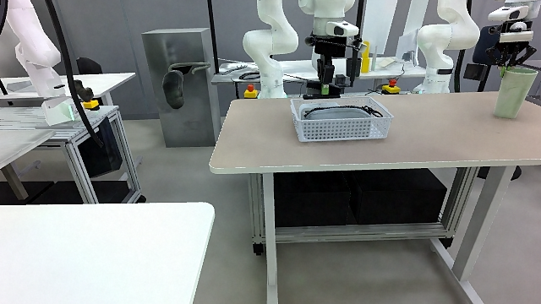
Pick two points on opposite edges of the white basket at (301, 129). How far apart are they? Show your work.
Physical size ≈ 29.8 cm
Edge pixels: (293, 120), (393, 116)
Size in pixels = sqrt((393 - 293)^2 + (120 - 116)^2) = 100 px
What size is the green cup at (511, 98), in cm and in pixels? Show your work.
Physical size ≈ 17.4 cm
Edge pixels: (505, 118), (522, 68)
Size in pixels = sqrt((522 - 505)^2 + (118 - 68)^2) = 53 px
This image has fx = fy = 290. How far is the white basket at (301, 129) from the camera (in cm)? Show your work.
Depth = focal length * physical size / size in pixels = 290 * 29.8 / 100 = 86.4 cm
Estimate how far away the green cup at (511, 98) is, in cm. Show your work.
Depth = focal length * physical size / size in pixels = 290 * 17.4 / 53 = 95.2 cm
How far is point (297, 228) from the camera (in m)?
1.59
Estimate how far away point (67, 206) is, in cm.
64.6
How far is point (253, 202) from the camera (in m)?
1.45
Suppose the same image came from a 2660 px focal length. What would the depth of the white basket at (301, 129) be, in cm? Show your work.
Depth = focal length * physical size / size in pixels = 2660 * 29.8 / 100 = 792.7 cm
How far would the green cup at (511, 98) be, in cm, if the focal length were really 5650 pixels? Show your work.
Depth = focal length * physical size / size in pixels = 5650 * 17.4 / 53 = 1854.9 cm
